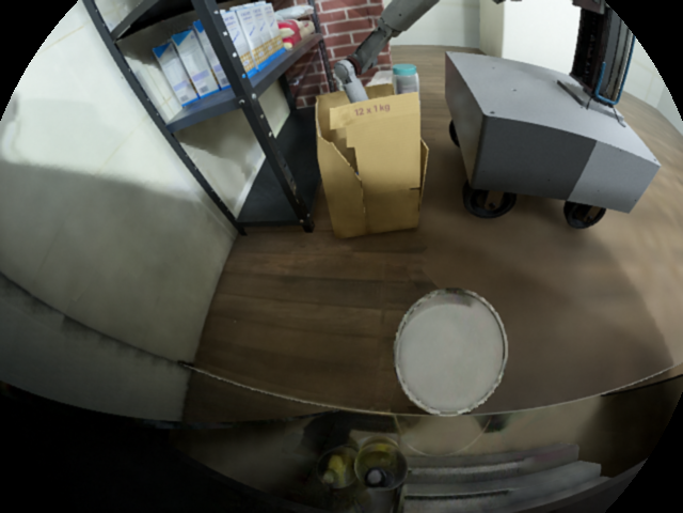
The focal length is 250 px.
> Which is closest to the camera between the white pail located at (469, 333) and pixel (359, 249)?
the white pail located at (469, 333)
> distance the brown cardboard box located at (364, 134) and the white pail located at (469, 333)
0.431 m
> Which is the more distant of the brown cardboard box located at (364, 134) and pixel (512, 222)?
pixel (512, 222)
> Could you check which is nearer to the camera, pixel (319, 139) or pixel (514, 260)?
pixel (319, 139)
> Guess how far pixel (303, 180) is from the lens.
0.852 m
> For this image, determine the depth of pixel (591, 231).
0.589 m
